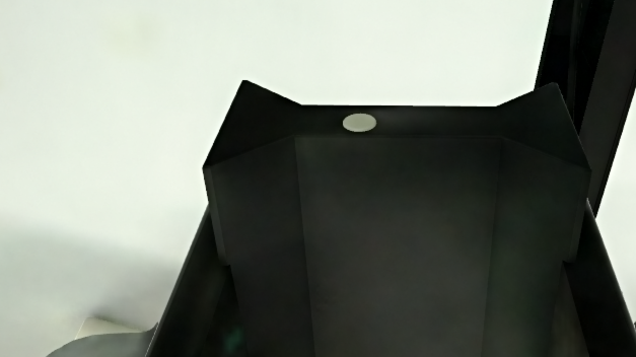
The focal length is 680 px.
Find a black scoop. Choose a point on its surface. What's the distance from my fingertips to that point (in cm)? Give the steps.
Where the fingertips would meet: pixel (398, 220), depth ≈ 10.4 cm
Black scoop: pixel (300, 208), depth ≈ 8.4 cm
Ahead = object depth - fingertip depth = 8.4 - 10.4 = -2.0 cm
Right of the fingertips ≈ -1.2 cm
Down from the fingertips ≈ -0.4 cm
Total distance = sqrt(ahead^2 + right^2 + down^2) = sqrt((-2.0)^2 + (-1.2)^2 + (-0.4)^2) = 2.4 cm
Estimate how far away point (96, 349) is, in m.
0.074
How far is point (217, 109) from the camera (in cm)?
17.6
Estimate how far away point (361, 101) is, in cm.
17.4
